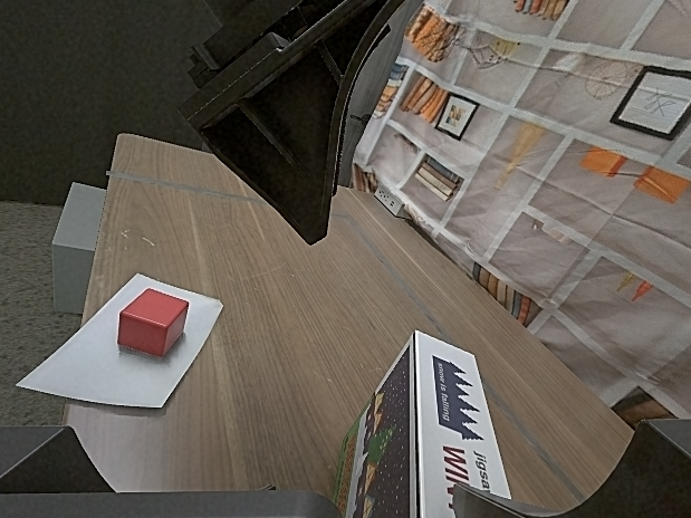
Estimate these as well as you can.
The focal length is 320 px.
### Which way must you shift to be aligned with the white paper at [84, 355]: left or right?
left

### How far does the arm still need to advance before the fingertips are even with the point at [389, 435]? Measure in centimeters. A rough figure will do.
approx. 7 centimeters

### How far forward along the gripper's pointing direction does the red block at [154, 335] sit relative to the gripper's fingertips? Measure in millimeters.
approx. 162 millimeters

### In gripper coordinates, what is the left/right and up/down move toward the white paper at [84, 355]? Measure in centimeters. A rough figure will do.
left: 25 centimeters, down: 2 centimeters

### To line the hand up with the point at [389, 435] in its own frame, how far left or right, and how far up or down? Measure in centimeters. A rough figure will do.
right: 2 centimeters, down: 3 centimeters

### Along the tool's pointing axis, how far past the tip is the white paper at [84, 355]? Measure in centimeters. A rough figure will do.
approx. 15 centimeters

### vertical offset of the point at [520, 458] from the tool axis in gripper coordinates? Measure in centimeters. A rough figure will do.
down: 20 centimeters

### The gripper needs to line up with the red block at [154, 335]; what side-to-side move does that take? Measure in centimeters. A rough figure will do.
left: 19 centimeters

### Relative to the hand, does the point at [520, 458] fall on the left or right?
right

